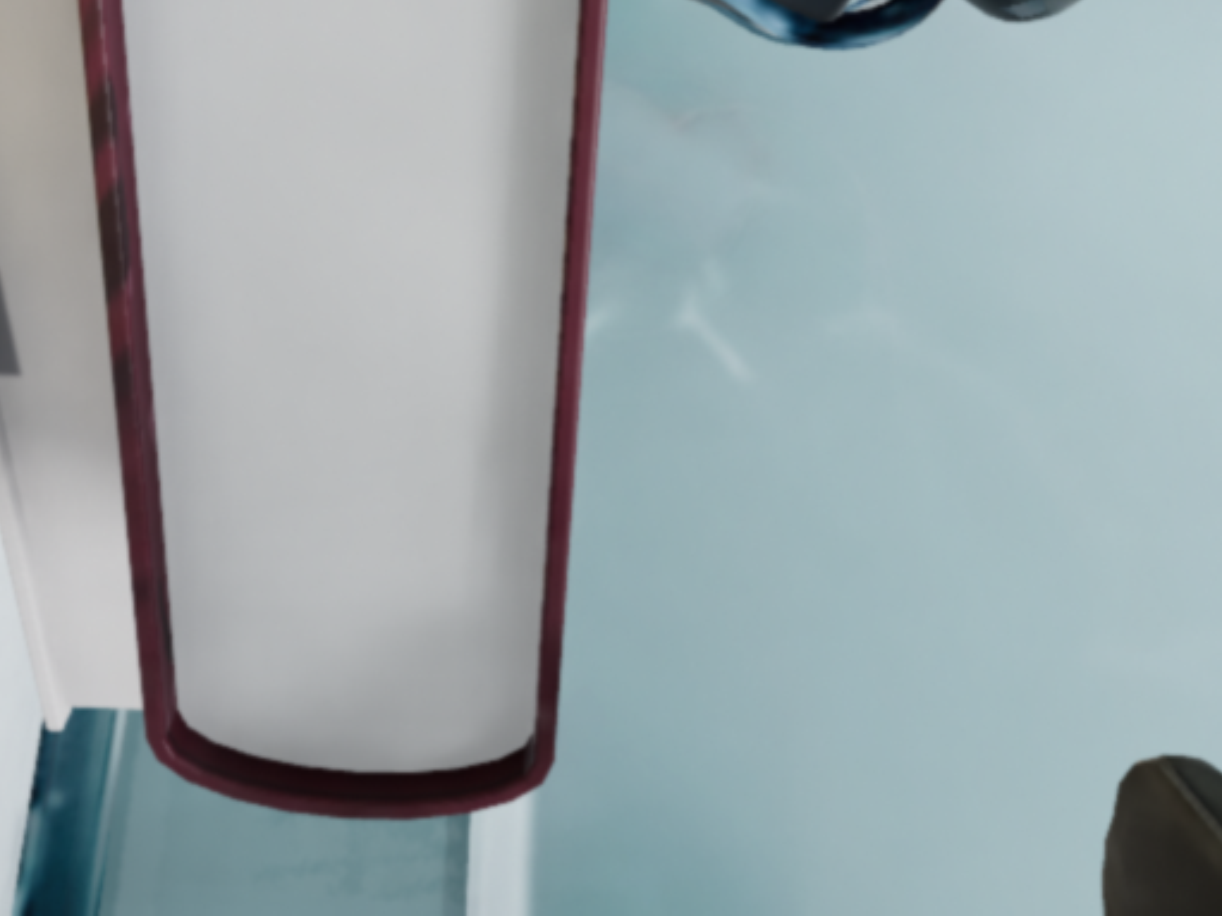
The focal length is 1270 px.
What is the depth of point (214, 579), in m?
0.13
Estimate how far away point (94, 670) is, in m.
0.21
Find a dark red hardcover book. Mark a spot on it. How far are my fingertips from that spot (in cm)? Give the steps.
Where the fingertips would meet: at (517, 795), depth ≈ 10.0 cm
Dark red hardcover book: at (335, 407), depth ≈ 11.8 cm
Forward = object depth − fingertip depth = 11.8 − 10.0 = 1.8 cm
Right of the fingertips ≈ -1.6 cm
Down from the fingertips ≈ -3.0 cm
Straight-line distance = √(forward² + right² + down²) = √(1.8² + (-1.6)² + (-3.0)²) = 3.8 cm
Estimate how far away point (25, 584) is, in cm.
19.4
